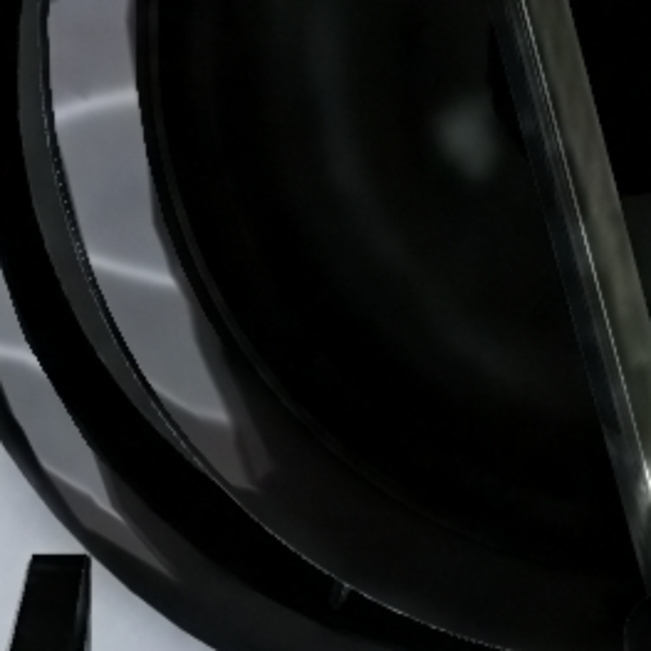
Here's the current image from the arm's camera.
Operator: Tell me the distance between pixel 399,268 and pixel 293,471.
1. 3.1 centimeters 2. 4.7 centimeters
Robot: 2.
Operator: Tell me the distance between pixel 8,176 and pixel 110,478.
1. 17.0 centimeters 2. 10.2 centimeters 3. 28.3 centimeters 4. 6.1 centimeters
Robot: 4.
Operator: Tell me the distance between pixel 303,184 and pixel 538,384.
1. 2.6 centimeters 2. 0.6 centimeters 3. 1.2 centimeters 4. 5.3 centimeters
Robot: 4.
